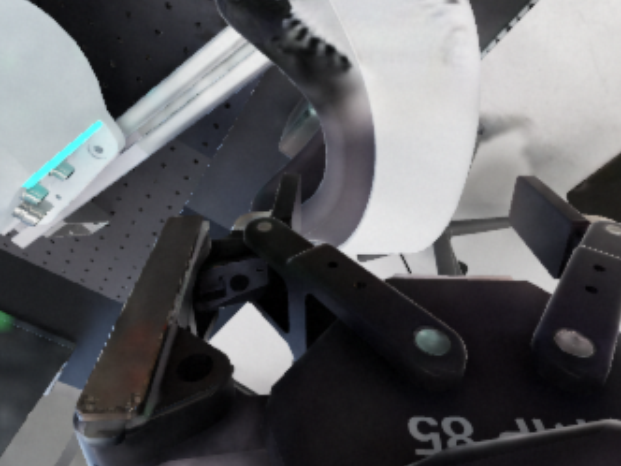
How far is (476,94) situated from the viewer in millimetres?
162

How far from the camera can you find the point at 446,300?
0.301 ft

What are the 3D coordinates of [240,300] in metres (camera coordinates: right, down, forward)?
(-0.020, 0.018, 0.120)

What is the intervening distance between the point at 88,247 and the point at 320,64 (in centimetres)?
45.2

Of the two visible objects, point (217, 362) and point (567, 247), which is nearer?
point (217, 362)

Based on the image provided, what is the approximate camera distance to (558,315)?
79 millimetres

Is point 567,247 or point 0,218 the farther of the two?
point 0,218

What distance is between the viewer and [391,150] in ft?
0.58

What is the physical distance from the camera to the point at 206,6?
11.08 inches

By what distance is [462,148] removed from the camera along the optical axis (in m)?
0.18

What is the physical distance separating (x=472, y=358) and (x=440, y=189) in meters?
0.13

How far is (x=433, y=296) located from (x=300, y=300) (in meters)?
0.03

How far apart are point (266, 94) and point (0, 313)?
1.962 ft

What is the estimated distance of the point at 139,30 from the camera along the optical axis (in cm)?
30.3

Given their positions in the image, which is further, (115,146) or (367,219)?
(115,146)

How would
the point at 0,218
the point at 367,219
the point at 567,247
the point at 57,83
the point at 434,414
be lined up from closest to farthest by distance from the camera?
1. the point at 434,414
2. the point at 567,247
3. the point at 367,219
4. the point at 57,83
5. the point at 0,218

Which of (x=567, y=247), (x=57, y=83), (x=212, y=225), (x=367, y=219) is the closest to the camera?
(x=567, y=247)

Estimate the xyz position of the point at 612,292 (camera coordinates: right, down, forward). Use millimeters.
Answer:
(63, 11, 83)

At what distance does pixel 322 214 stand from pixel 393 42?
9.8 centimetres

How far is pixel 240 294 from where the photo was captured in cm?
11.9

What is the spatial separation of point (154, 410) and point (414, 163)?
0.15 metres

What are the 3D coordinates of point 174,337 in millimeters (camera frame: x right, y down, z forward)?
(-25, 18, 80)

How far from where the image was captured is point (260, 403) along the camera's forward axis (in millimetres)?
80
